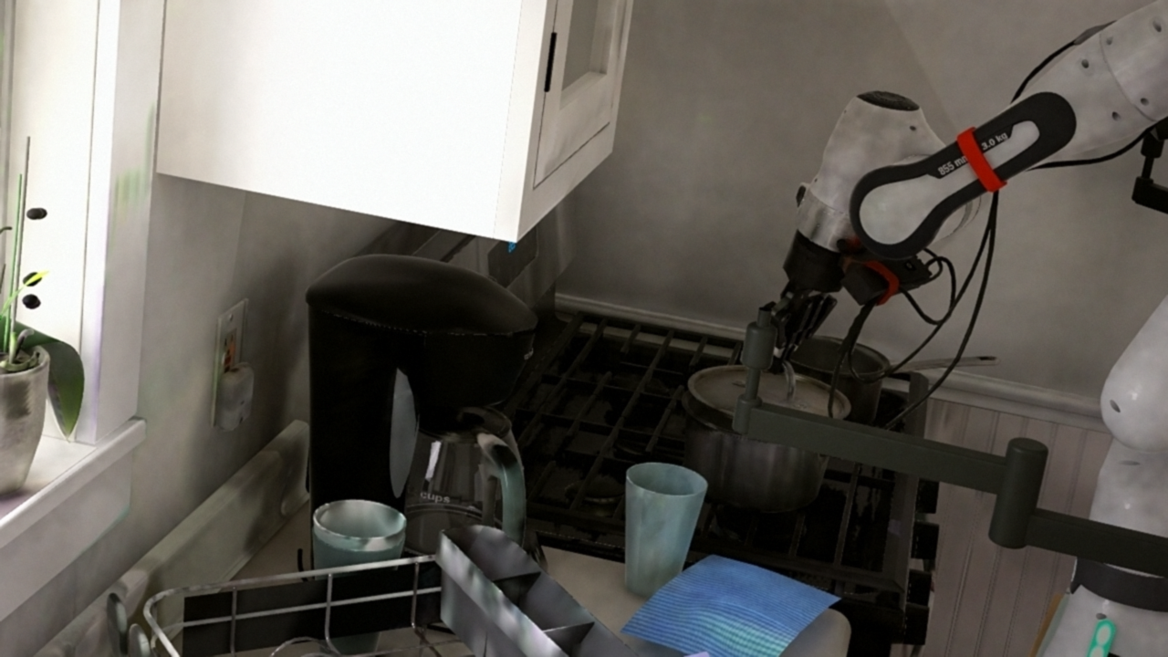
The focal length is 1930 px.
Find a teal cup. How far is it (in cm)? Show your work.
Location: (660, 499)
Edges: (625, 530), (693, 531)
Size in the image = √((693 − 625)² + (531 − 530)²) = 68 px
True size ≈ 7.3 cm
Distance = focal length × true size ÷ size in the image = 1930 × 7.3 ÷ 68 = 207.2 cm
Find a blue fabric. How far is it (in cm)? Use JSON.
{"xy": [685, 608], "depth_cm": 198.7}
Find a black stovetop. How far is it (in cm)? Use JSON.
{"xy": [555, 516], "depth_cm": 218.4}
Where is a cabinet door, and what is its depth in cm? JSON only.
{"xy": [582, 29], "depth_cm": 175.0}
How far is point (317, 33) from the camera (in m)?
1.61
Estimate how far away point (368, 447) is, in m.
1.95
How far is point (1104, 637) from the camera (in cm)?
200.8
